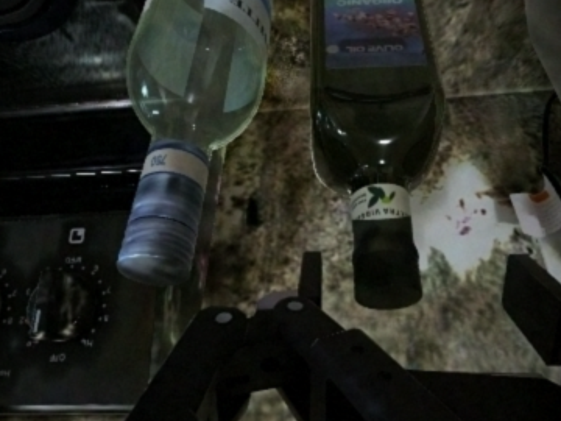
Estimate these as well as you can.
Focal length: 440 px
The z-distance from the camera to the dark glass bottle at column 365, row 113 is 22 cm.
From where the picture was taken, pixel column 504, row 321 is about 35 cm away.
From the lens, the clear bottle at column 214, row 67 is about 22 cm away.
